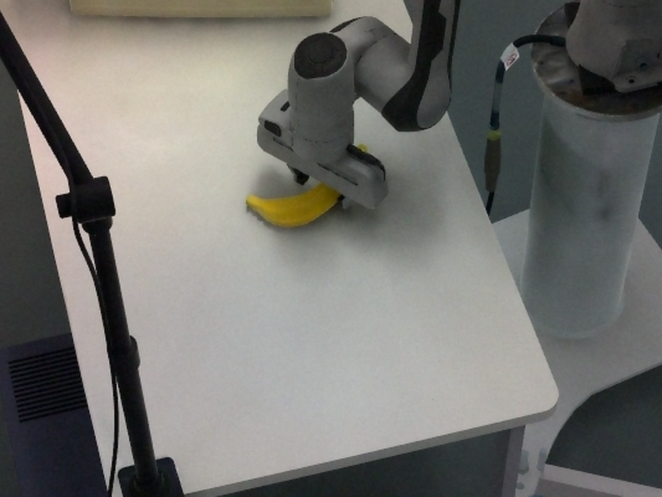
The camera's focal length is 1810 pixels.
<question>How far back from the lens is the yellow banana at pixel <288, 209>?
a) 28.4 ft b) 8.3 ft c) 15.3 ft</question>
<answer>b</answer>
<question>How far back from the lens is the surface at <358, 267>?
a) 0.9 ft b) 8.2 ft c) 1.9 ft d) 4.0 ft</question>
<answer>b</answer>
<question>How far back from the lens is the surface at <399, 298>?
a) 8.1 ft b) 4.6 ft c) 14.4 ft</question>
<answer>a</answer>
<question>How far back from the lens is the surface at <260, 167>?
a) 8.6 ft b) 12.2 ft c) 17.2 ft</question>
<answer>a</answer>
